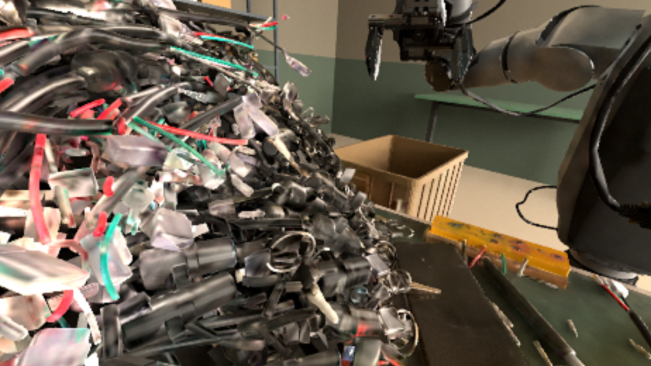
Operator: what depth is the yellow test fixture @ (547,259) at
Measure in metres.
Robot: 0.293
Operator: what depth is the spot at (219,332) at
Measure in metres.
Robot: 0.173
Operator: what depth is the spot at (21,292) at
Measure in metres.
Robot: 0.115
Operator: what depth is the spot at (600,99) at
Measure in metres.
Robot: 0.321
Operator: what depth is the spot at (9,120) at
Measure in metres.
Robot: 0.127
